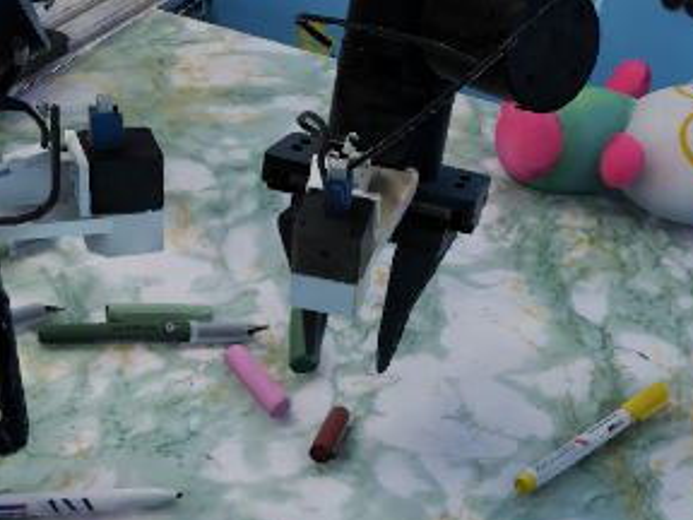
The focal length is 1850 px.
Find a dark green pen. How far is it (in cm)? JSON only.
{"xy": [85, 331], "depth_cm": 97.4}
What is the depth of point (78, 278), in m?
1.039
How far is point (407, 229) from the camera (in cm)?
86.3
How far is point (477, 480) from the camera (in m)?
0.943
